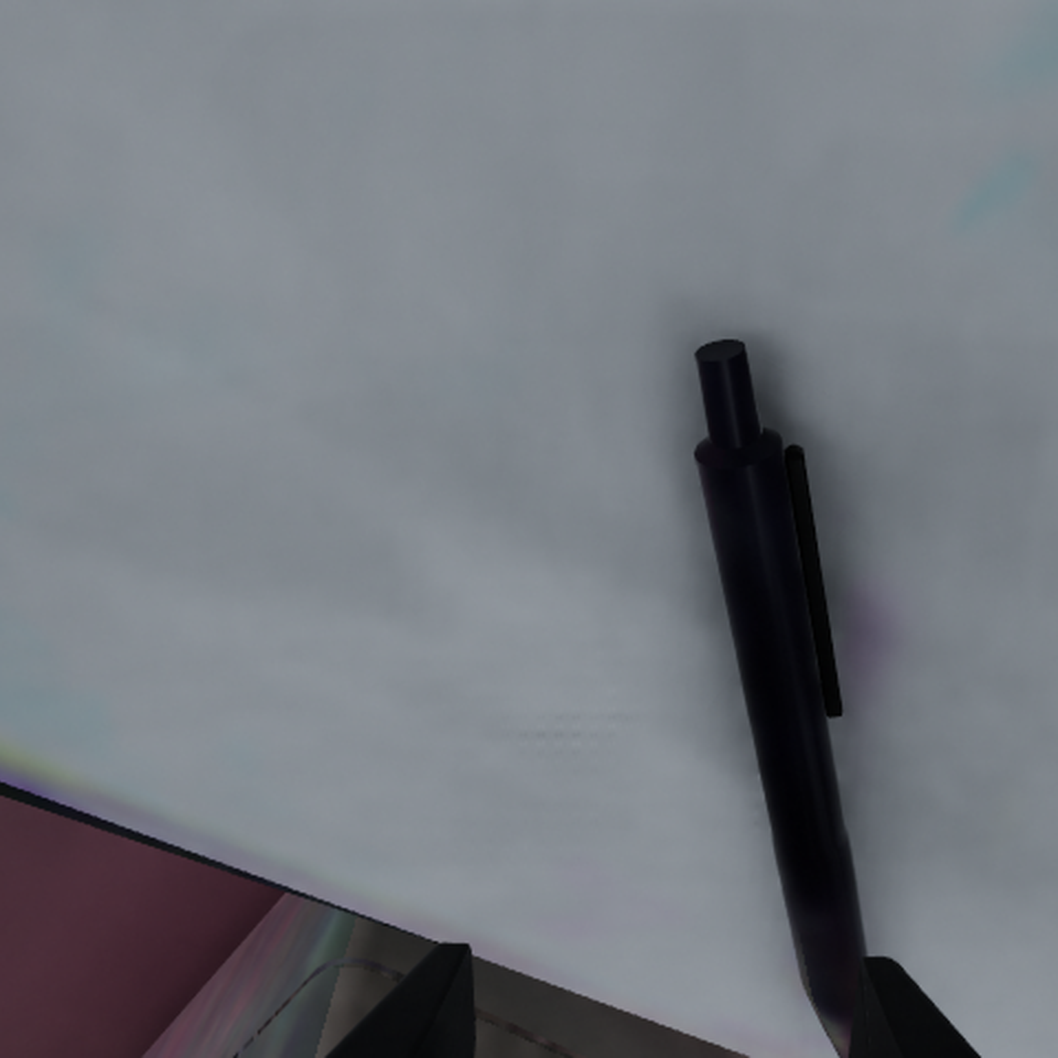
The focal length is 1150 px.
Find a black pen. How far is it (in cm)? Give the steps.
Position in the image: (805, 803)
Edges: (745, 706), (839, 687)
Apparent span = sqrt((839 - 745)**2 + (706 - 687)**2) = 96 px
True span ~ 1.1 cm
Depth = focal length * true span / apparent span = 1150 * 1.1 / 96 = 13.2 cm
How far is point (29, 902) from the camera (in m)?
0.26
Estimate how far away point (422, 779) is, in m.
0.15
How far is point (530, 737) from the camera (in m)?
0.15
